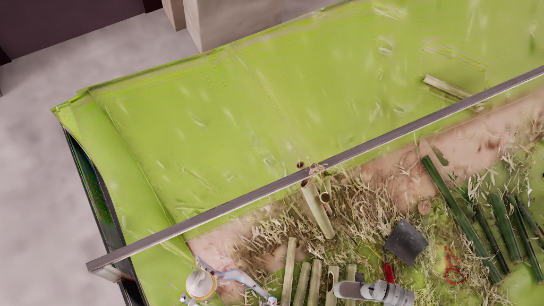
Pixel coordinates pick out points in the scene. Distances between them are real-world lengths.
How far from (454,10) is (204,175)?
1250 millimetres

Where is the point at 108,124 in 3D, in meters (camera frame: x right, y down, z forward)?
(-0.577, -0.100, 1.672)

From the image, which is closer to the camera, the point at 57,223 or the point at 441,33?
the point at 441,33

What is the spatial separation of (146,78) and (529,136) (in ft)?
4.761

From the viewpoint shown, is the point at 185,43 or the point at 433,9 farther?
the point at 185,43

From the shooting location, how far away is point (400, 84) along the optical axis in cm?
183.2

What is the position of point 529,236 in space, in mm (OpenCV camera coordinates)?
(899, 292, 1655)

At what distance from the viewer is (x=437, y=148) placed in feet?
5.740

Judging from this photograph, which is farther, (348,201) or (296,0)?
(296,0)

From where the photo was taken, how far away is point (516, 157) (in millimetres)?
1760

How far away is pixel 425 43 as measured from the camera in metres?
1.910

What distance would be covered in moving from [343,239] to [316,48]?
753 millimetres

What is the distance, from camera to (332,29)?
1.898 m

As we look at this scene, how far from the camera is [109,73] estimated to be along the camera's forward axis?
2603 mm

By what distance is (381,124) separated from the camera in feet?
5.789

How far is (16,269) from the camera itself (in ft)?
7.229

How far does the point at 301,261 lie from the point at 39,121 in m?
1.678
